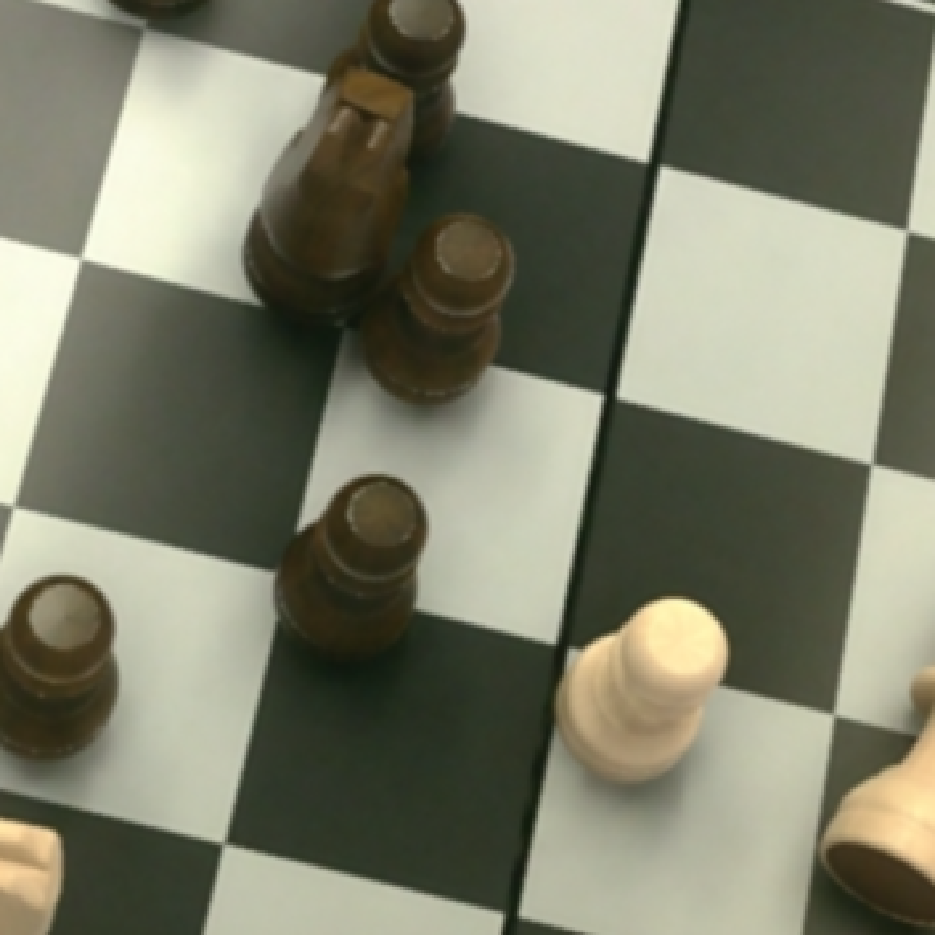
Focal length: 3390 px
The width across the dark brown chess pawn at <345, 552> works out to 1.5 cm.
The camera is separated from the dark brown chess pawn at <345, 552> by 35.6 cm.
